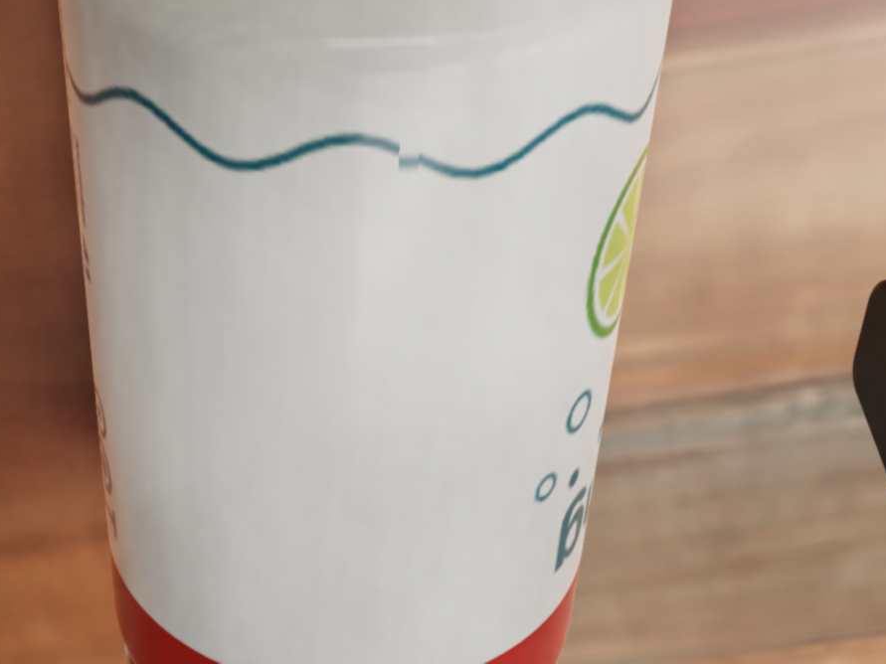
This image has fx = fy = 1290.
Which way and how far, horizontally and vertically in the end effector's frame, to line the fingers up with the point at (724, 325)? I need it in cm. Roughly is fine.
Move the gripper 5 centimeters right and 3 centimeters down.
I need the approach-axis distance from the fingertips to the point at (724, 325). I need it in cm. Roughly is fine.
Estimated 5 centimeters.
